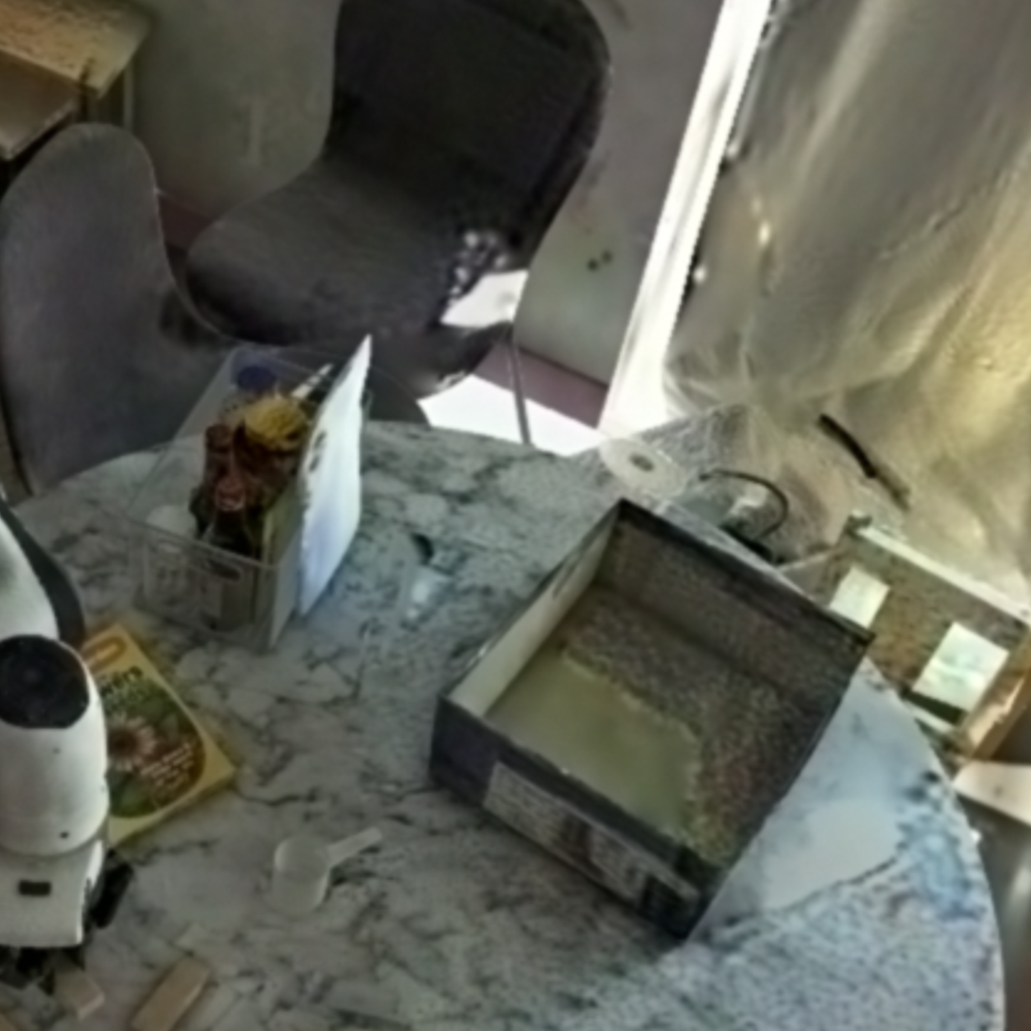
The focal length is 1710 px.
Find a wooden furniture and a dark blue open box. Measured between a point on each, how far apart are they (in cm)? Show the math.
Wooden furniture: pixel (70, 45), depth ≈ 271.4 cm
Dark blue open box: pixel (702, 692), depth ≈ 159.5 cm
Difference across the image ≈ 121.3 cm
Depth difference = 271.4 - 159.5 = 111.9 cm
Distance = sqrt(difference across the image^2 + depth difference^2) = sqrt(121.3^2 + 111.9^2) = 165.0 cm
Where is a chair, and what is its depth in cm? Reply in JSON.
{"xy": [417, 197], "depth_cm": 249.4}
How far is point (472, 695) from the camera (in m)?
1.495
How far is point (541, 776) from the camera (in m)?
1.405
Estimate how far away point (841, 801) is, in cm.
153.2
